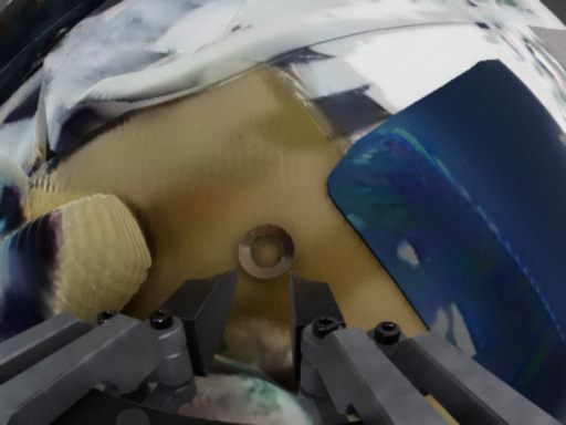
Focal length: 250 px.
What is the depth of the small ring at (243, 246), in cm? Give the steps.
Actual size ≈ 3.2 cm
Edges: (238, 251), (295, 251)
Apparent size = 295 − 238 = 57 px
Distance from the camera = focal length × actual size ÷ apparent size = 250 × 3.2 ÷ 57 = 14.0 cm
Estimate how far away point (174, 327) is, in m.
0.048
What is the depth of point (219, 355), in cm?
13.0
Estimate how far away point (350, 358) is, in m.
0.031
